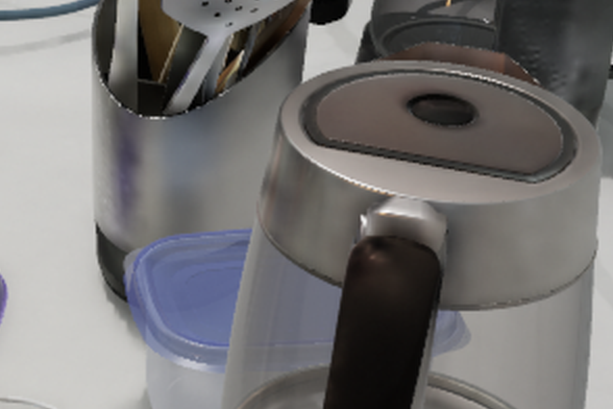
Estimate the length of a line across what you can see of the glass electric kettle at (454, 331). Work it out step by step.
Physical size ≈ 13.7 cm
Edge pixels: (235, 305), (589, 347)
Size in pixels = √((589 − 235)² + (347 − 305)²) = 356 px
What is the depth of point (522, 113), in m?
0.667
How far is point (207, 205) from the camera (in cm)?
93.5
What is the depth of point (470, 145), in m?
0.643
